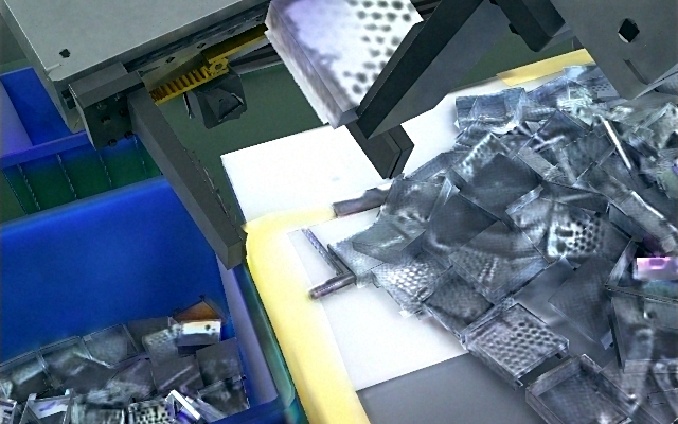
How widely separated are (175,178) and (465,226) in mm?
255

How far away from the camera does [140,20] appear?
331 mm

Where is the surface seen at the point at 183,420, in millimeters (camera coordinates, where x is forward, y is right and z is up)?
(702, -138, -185)

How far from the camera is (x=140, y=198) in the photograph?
827 millimetres

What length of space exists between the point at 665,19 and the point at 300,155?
55.6 centimetres

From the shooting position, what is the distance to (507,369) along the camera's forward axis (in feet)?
1.458

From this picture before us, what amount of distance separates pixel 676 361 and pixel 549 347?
0.231 feet

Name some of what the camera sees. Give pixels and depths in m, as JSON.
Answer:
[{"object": "shallow grey metal box", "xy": [500, 348], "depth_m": 0.458}]

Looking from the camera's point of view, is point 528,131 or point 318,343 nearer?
point 318,343

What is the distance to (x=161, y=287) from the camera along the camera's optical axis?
0.889 meters

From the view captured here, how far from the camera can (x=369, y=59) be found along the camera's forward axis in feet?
0.797

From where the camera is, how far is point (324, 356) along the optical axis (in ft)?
1.603

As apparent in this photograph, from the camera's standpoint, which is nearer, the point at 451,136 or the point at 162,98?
the point at 162,98

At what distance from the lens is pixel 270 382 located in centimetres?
59.4

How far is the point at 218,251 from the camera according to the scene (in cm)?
32.6

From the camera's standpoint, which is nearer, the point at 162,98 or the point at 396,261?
the point at 162,98

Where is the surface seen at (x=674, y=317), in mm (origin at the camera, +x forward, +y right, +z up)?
(413, 175, -55)

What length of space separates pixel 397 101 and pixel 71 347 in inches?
27.02
